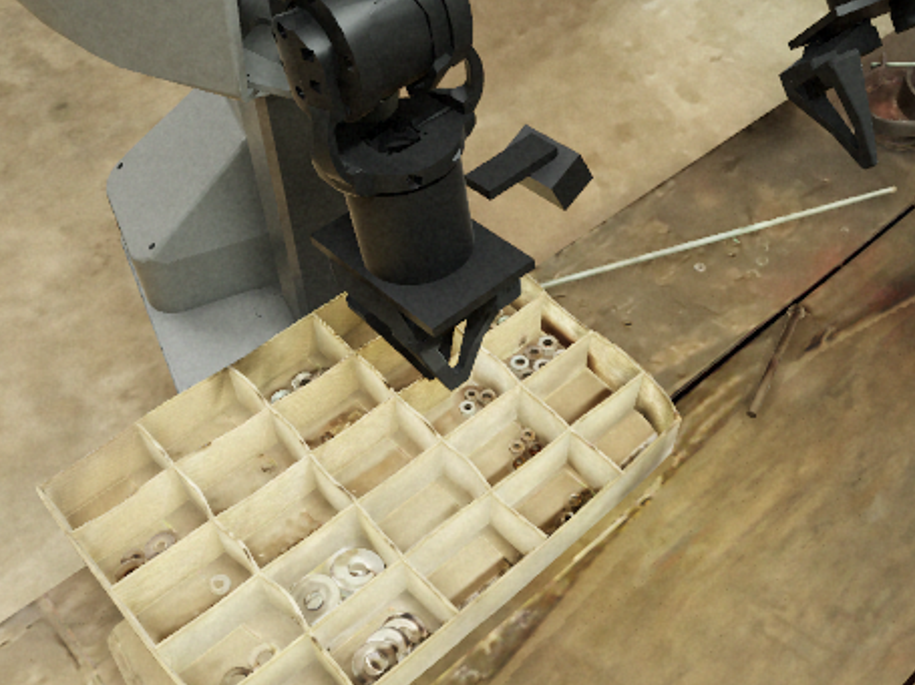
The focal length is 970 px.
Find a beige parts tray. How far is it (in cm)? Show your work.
Position in the image: (194, 477)
Edges: (118, 665), (608, 341)
Size in the image = √((608 − 118)² + (665 − 341)²) = 587 px
Real size ≈ 34.4 cm
Distance = focal length × real size ÷ size in the image = 970 × 34.4 ÷ 587 = 56.8 cm
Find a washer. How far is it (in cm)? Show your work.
Position in the image: (346, 561)
Edges: (336, 582), (374, 552)
Size in the image = √((374 − 336)² + (582 − 552)²) = 48 px
Real size ≈ 2.8 cm
Distance = focal length × real size ÷ size in the image = 970 × 2.8 ÷ 48 = 56.6 cm
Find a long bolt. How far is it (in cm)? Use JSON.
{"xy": [793, 312], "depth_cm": 67.7}
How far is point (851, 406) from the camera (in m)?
0.641
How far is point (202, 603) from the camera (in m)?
0.540
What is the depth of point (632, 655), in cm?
53.5
